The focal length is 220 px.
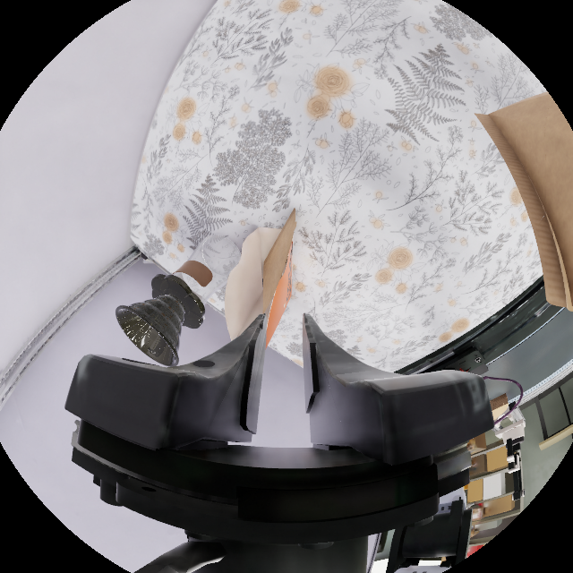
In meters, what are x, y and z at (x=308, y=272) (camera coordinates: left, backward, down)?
(-0.036, -0.369, -0.023)

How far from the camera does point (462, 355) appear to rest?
0.356 metres

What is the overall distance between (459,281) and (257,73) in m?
0.433

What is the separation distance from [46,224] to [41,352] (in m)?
0.258

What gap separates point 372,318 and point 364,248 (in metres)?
0.141

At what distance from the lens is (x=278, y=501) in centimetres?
2.0

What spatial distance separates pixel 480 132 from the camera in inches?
6.38

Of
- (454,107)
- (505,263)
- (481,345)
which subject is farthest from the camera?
(481,345)

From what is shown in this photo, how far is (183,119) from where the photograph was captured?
0.259 m

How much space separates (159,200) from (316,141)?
30.5 centimetres

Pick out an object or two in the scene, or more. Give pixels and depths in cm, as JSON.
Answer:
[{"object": "brown coffee filter", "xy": [273, 271], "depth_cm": 30.5}, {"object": "dark dripper", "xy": [155, 336], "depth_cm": 28.1}]

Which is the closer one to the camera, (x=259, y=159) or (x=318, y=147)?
(x=318, y=147)

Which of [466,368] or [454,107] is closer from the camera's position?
[454,107]

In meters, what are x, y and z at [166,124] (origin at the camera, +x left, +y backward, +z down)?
(0.199, -0.266, -0.269)

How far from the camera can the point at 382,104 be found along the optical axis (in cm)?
19.1

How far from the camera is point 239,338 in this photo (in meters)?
0.099

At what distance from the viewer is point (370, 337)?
41.6cm

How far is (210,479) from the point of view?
0.020m
